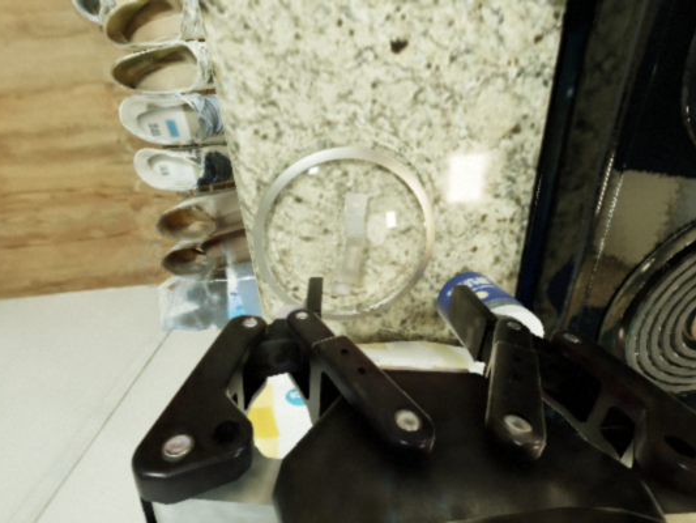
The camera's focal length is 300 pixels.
Seen from the camera, the white trainer at (196, 168) lies at a depth of 0.608m.
Relative to the camera, the glass pot lid at (340, 205) sits at a depth of 0.269m.
Looking at the point at (580, 464) and the point at (581, 127), the one further back is the point at (581, 127).
Looking through the camera, the point at (280, 382) is about 0.295m away.
The camera depth at the point at (618, 211) is 0.258m.
The distance from the camera to the point at (0, 364) comes out to 0.802m.
Judging by eye, the point at (455, 433) is 0.074m from the camera.
Measured point to point, the point at (280, 382) and the white trainer at (196, 168) are 0.505m apart.
